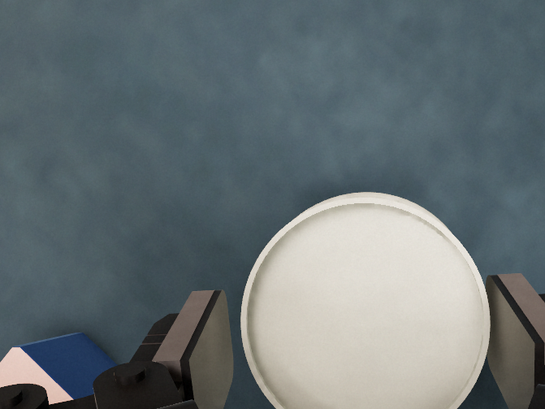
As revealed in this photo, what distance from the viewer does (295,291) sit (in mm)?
150

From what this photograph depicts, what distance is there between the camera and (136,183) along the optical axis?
25.7 cm

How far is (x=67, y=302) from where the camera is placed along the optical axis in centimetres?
25.5

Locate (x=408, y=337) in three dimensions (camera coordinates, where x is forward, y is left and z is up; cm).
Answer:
(14.6, -2.9, -2.8)

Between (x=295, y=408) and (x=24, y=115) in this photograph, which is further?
(x=24, y=115)

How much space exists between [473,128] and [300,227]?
0.117m

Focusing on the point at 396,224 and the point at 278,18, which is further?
the point at 278,18

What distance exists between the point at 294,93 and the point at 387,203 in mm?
116

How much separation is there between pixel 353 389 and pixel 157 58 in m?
0.159

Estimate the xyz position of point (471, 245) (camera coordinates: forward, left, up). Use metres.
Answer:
(0.239, -0.069, -0.014)

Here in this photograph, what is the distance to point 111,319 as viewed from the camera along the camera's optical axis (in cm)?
25.3

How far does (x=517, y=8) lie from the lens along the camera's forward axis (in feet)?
0.804

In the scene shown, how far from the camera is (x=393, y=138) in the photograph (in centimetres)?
24.6

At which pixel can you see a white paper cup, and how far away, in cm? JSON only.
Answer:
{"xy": [355, 358], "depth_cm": 14.7}

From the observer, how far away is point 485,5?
9.71 inches

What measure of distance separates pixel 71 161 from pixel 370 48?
117mm

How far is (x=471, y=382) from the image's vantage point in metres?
0.139

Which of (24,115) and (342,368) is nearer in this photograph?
(342,368)
